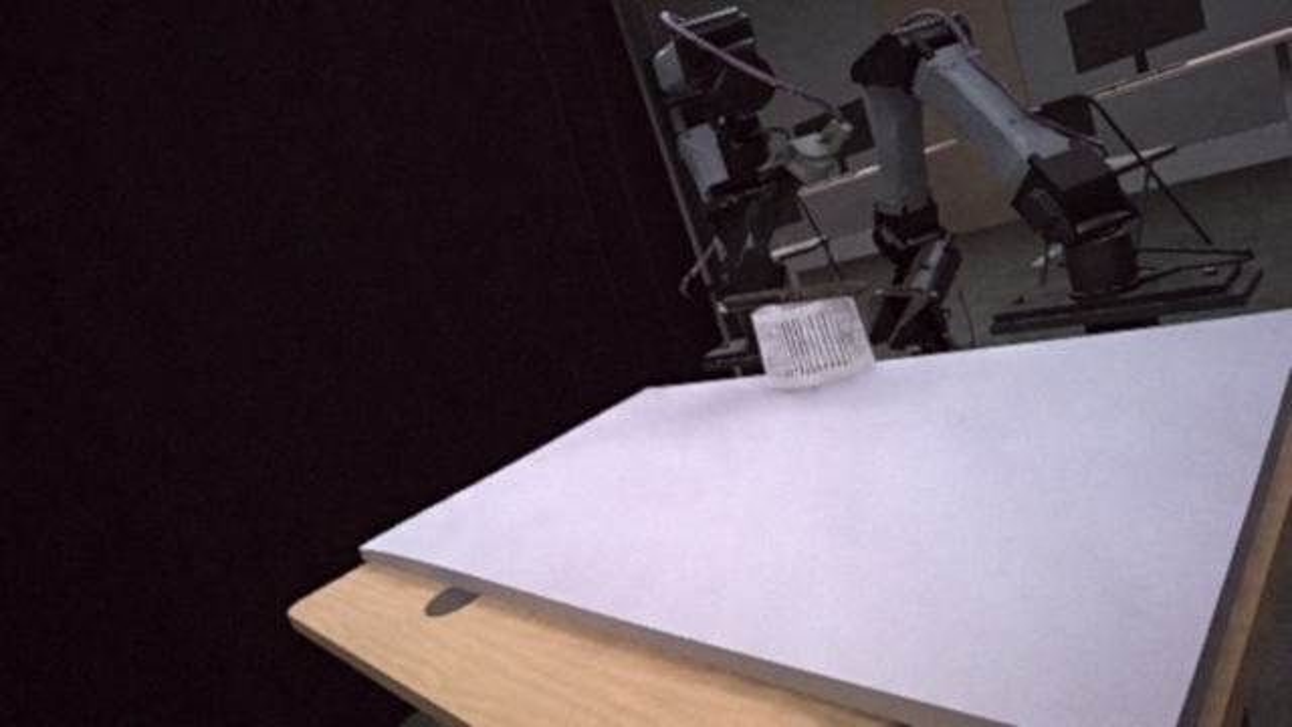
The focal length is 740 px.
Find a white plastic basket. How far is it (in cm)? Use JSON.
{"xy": [772, 314], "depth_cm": 86.5}
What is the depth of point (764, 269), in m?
1.047
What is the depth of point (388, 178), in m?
1.713
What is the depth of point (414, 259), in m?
1.721
